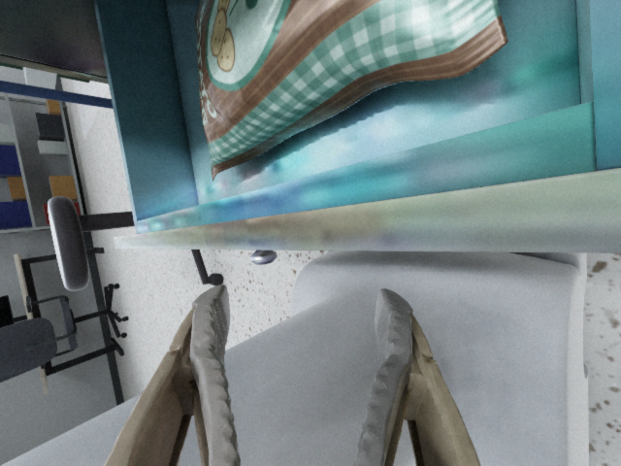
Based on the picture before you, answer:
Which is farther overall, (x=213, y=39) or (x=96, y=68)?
(x=96, y=68)

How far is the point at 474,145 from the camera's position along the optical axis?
8.8 cm

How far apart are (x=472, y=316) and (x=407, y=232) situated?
0.775ft

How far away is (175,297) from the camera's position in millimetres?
1691

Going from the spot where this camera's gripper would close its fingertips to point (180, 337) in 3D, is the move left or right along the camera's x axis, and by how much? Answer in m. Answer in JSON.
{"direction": "left", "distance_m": 0.046}

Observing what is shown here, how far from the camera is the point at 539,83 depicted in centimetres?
14.3

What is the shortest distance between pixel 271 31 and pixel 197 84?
27.2 cm

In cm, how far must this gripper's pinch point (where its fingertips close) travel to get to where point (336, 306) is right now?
14.2

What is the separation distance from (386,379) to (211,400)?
0.179ft

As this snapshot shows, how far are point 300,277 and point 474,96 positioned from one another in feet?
1.186

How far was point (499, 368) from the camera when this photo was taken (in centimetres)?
25.1

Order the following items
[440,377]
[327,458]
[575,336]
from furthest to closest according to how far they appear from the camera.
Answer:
[575,336]
[327,458]
[440,377]

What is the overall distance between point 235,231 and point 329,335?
0.126 m

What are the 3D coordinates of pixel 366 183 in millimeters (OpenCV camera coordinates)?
(25, -22, 119)

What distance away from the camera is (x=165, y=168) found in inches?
16.39

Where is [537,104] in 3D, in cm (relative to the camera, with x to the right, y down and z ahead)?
(12.2, -6.9, 14.5)

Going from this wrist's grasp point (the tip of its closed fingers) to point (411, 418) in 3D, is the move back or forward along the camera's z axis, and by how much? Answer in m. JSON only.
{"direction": "back", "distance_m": 0.039}

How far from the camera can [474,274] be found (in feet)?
0.960

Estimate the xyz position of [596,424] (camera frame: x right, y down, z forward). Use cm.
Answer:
(43.8, 29.4, 41.2)

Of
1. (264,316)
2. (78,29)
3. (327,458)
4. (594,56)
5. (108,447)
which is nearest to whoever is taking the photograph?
(594,56)

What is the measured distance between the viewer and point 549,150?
7.6cm

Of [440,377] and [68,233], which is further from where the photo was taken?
[68,233]

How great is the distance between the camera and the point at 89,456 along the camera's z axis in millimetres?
132

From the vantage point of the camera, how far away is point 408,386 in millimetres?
97

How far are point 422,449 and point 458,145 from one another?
11.1 centimetres

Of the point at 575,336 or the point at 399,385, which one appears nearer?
the point at 399,385

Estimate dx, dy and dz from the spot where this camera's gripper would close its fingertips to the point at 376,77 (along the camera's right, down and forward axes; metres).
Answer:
(0.045, -0.132, 0.020)
